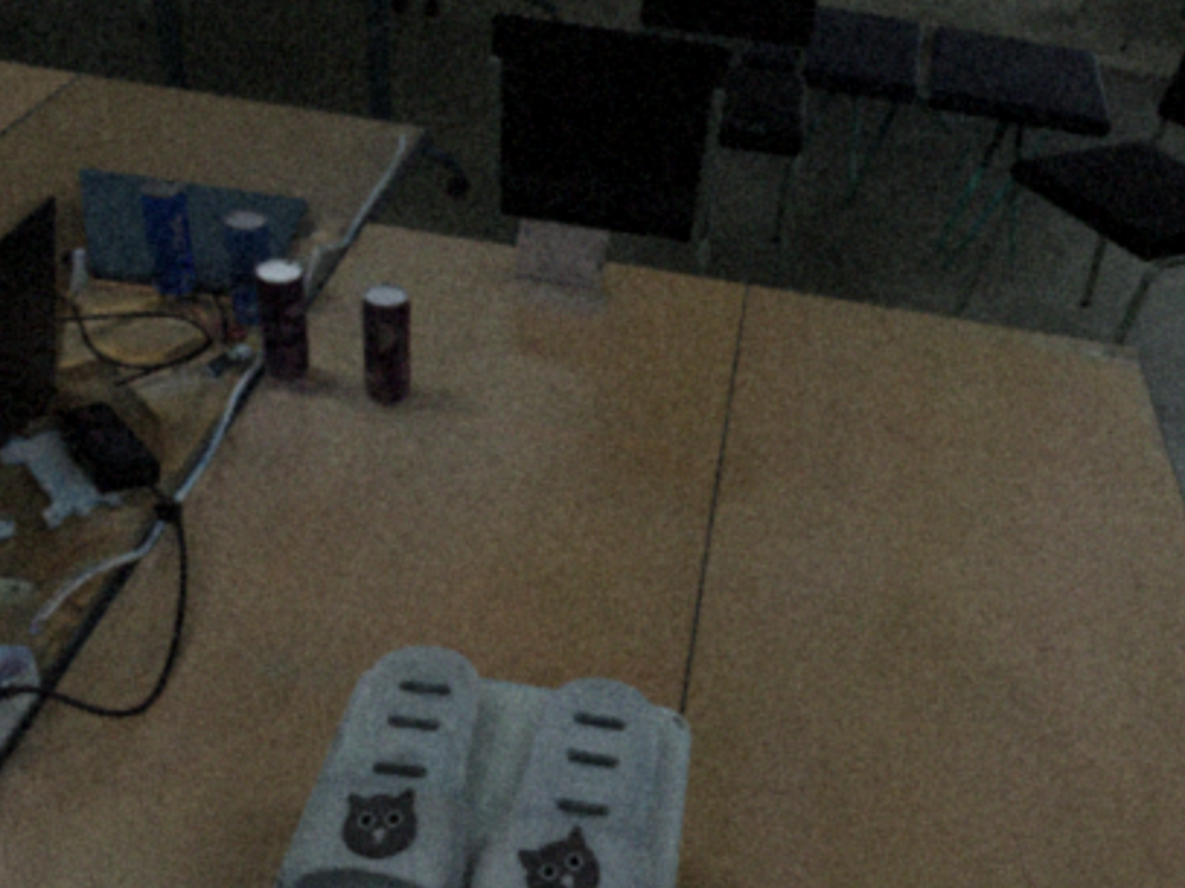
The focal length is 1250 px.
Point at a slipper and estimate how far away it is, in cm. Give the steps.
Location: (347, 863)
Edge pixels: (311, 799), (465, 838)
Size in pixels = sqrt((465 - 311)^2 + (838 - 799)^2) = 159 px
Actual size ≈ 9.8 cm
Depth = focal length * actual size / size in pixels = 1250 * 9.8 / 159 = 77.0 cm
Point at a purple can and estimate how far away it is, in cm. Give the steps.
Location: (379, 353)
Edge pixels: (385, 283), (385, 404)
Size in pixels = 404 - 283 = 121 px
Actual size ≈ 13.8 cm
Depth = focal length * actual size / size in pixels = 1250 * 13.8 / 121 = 142.6 cm
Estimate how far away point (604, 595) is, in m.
1.248
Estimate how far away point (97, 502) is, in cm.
126.4
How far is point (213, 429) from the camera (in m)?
1.382
